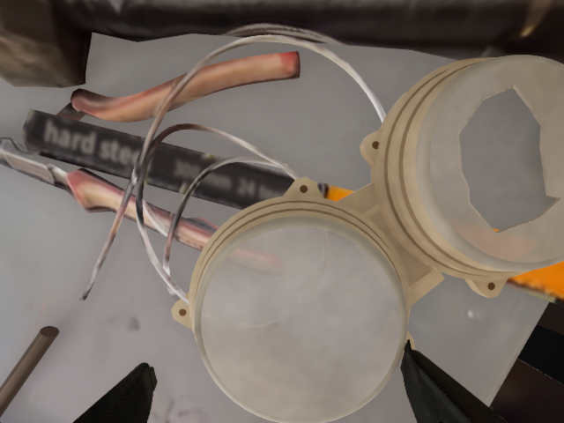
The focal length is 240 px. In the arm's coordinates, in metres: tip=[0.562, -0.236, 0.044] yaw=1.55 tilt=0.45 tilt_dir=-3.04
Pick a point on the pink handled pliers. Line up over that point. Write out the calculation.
Pink handled pliers: pixel (104, 192)
Where the gripper would land: (283, 333)
Gap right in the image: about -0.089 m
Gap up in the image: about 0.072 m
Image right, in the arm's axes = (cos(yaw), sin(yaw)) = (cos(1.55), sin(1.55)) = (0.021, 1.000)
Image up, in the arm's axes = (-sin(yaw), cos(yaw)) = (-1.000, 0.021)
Move = gap right * image right + gap up * image up = -0.089 * (0.021, 1.000) + 0.072 * (-1.000, 0.021) = (-0.074, -0.087) m
Goal = tip + move = (0.562, -0.236) + (-0.074, -0.087) = (0.488, -0.323) m
Distance to move = sqrt((-0.074)^2 + (-0.087)^2) = 0.114 m
Already lined up (within 0.02 m)? 0.114 >= 0.02, so no
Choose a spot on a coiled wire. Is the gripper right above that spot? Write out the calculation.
Coiled wire: pixel (137, 171)
Where the gripper would land: (283, 333)
Gap right in the image: about -0.068 m
Gap up in the image: about 0.081 m
Image right, in the arm's axes = (cos(yaw), sin(yaw)) = (cos(1.55), sin(1.55)) = (0.021, 1.000)
Image up, in the arm's axes = (-sin(yaw), cos(yaw)) = (-1.000, 0.021)
Move = gap right * image right + gap up * image up = -0.068 * (0.021, 1.000) + 0.081 * (-1.000, 0.021) = (-0.082, -0.066) m
Goal = tip + move = (0.562, -0.236) + (-0.082, -0.066) = (0.480, -0.302) m
Distance to move = sqrt((-0.082)^2 + (-0.066)^2) = 0.105 m
Lined up (within 0.02 m)? 0.105 >= 0.02, so no
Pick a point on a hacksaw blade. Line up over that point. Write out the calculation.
Hacksaw blade: pixel (117, 156)
Where the gripper would land: (283, 333)
Gap right in the image: about -0.082 m
Gap up in the image: about 0.090 m
Image right, in the arm's axes = (cos(yaw), sin(yaw)) = (cos(1.55), sin(1.55)) = (0.021, 1.000)
Image up, in the arm's axes = (-sin(yaw), cos(yaw)) = (-1.000, 0.021)
Move = gap right * image right + gap up * image up = -0.082 * (0.021, 1.000) + 0.090 * (-1.000, 0.021) = (-0.092, -0.080) m
Goal = tip + move = (0.562, -0.236) + (-0.092, -0.080) = (0.470, -0.316) m
Distance to move = sqrt((-0.092)^2 + (-0.080)^2) = 0.122 m
Already lined up (within 0.02 m)? 0.122 >= 0.02, so no
